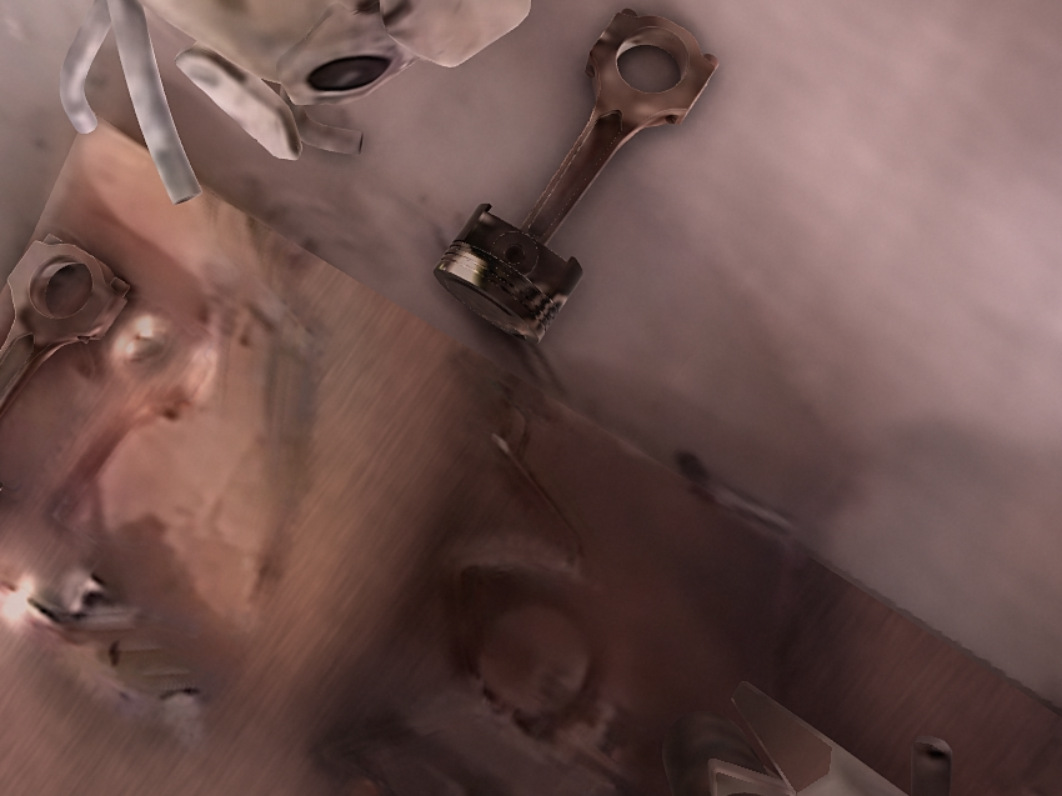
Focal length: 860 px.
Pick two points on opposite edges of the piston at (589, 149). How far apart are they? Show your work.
Actual size ≈ 20.0 cm
Endpoints: (479, 315), (674, 23)
Size in pixels = √((674 - 479)² + (315 - 23)²) = 351 px
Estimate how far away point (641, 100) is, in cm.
48.1
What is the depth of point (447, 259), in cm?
46.4
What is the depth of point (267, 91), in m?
0.468
